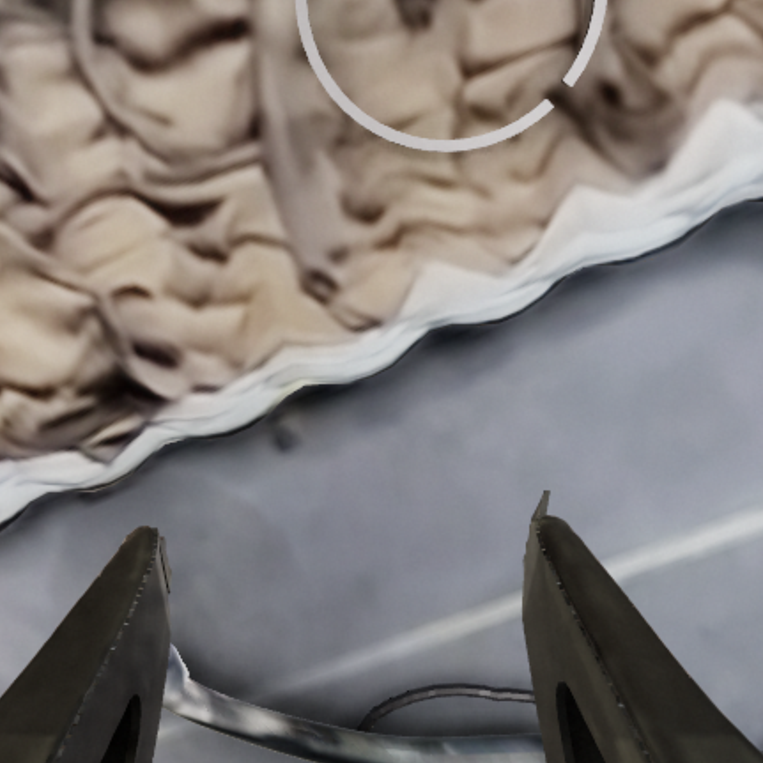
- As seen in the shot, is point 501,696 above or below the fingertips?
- Below.
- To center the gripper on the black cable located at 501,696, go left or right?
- Right.
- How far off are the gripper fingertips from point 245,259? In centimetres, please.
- Approx. 8.7 centimetres.
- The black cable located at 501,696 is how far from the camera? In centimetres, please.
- Approx. 20.7 centimetres.
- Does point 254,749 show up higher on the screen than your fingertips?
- No.
